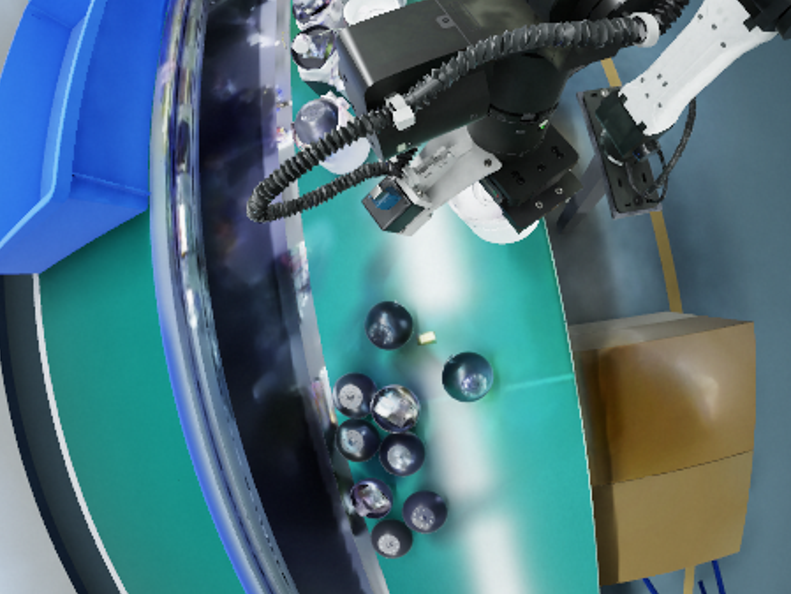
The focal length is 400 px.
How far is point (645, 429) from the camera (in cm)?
73.0
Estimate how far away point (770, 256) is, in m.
1.18
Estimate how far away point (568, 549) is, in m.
0.56
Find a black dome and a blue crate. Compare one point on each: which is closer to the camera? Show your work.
Black dome: pixel (474, 381), depth ≈ 53.7 cm
Blue crate: pixel (43, 208), depth ≈ 26.0 cm
Comparison: 26.0 < 53.7
Closer to the camera: blue crate
